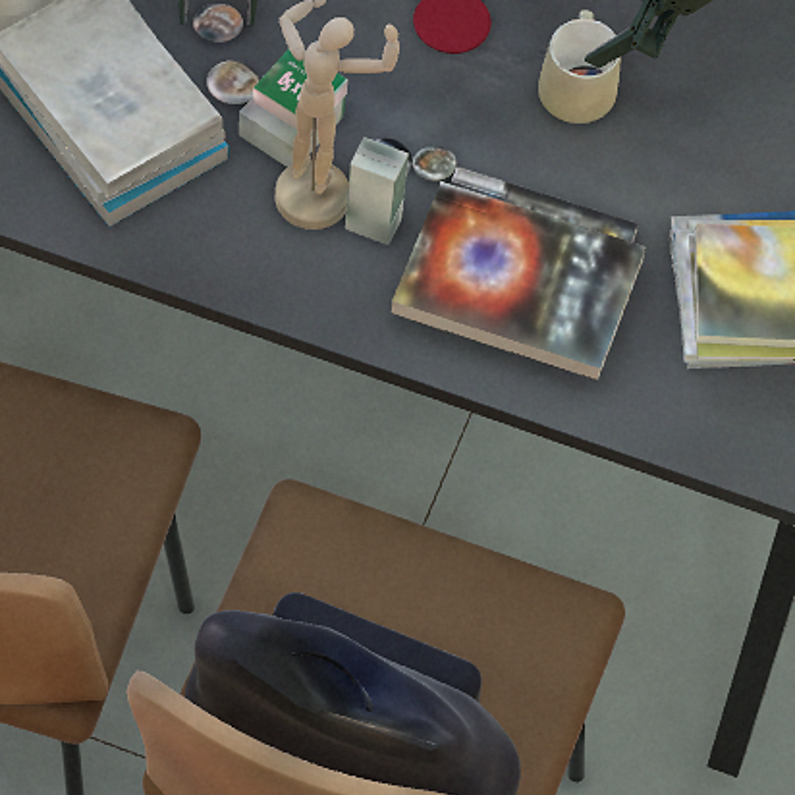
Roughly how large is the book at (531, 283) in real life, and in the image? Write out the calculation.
Physical span ≈ 23.8 cm
Endpoints: (415, 246), (622, 313)
Apparent span = √((622 - 415)² + (313 - 246)²) = 218 px
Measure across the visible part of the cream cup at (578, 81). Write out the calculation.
Physical span ≈ 11.4 cm
Endpoints: (569, 121), (594, 21)
Apparent span = √((594 - 569)² + (121 - 21)²) = 103 px
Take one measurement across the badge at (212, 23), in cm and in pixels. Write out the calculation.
Physical span ≈ 5.7 cm
Endpoints: (192, 23), (242, 23)
Apparent span = 242 - 192 = 50 px
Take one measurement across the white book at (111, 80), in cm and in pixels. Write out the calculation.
Physical span ≈ 15.7 cm
Endpoints: (52, 128), (159, 42)
Apparent span = √((159 - 52)² + (128 - 42)²) = 137 px
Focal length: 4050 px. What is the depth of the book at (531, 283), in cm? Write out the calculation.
Depth = focal length · physical span / apparent span = 4050 · 23.8 / 218 = 442.2 cm
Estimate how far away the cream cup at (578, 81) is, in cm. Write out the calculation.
Depth = focal length · physical span / apparent span = 4050 · 11.4 / 103 = 448.3 cm
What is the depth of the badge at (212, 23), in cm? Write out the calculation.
Depth = focal length · physical span / apparent span = 4050 · 5.7 / 50 = 461.7 cm
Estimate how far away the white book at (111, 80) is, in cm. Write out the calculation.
Depth = focal length · physical span / apparent span = 4050 · 15.7 / 137 = 464.1 cm
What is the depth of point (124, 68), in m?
4.489
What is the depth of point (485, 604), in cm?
455.7
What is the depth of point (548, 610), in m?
4.554
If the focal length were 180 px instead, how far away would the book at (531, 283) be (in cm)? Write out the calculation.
Depth = focal length · physical span / apparent span = 180 · 23.8 / 218 = 19.7 cm
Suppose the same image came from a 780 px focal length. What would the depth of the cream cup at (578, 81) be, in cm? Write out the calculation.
Depth = focal length · physical span / apparent span = 780 · 11.4 / 103 = 86.3 cm
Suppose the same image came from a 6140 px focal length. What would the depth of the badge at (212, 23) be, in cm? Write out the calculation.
Depth = focal length · physical span / apparent span = 6140 · 5.7 / 50 = 700.0 cm
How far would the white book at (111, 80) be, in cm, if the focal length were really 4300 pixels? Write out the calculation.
Depth = focal length · physical span / apparent span = 4300 · 15.7 / 137 = 492.8 cm
